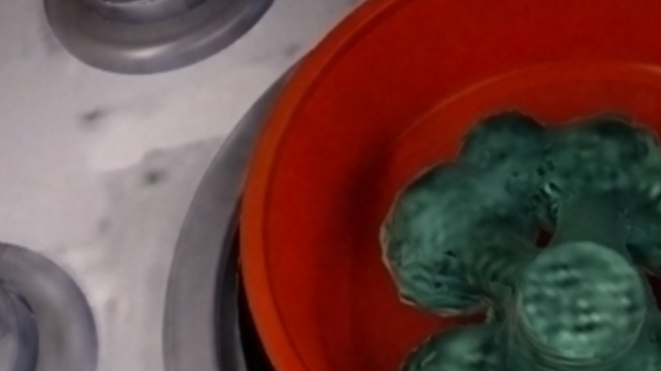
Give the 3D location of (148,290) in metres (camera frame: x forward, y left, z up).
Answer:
(0.210, 0.033, -0.019)

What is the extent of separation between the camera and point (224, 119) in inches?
8.92

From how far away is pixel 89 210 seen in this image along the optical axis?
0.728 ft

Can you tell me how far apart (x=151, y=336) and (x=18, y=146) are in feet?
0.18

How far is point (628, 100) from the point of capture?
0.599 feet

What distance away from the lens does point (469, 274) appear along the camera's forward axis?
15.0 centimetres

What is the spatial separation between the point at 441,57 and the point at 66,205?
8.4 centimetres

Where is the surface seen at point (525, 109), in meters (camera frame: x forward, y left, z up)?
(0.186, -0.031, 0.012)

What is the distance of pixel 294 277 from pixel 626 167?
0.05m

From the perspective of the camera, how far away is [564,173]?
154 millimetres

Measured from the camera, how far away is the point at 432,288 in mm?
152

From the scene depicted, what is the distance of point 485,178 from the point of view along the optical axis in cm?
15.6

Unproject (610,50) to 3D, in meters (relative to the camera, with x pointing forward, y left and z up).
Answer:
(0.185, -0.045, 0.022)

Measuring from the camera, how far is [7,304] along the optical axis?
0.657 ft

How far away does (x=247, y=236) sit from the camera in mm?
153

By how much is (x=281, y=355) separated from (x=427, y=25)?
6.1cm

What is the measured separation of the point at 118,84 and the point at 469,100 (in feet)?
0.27
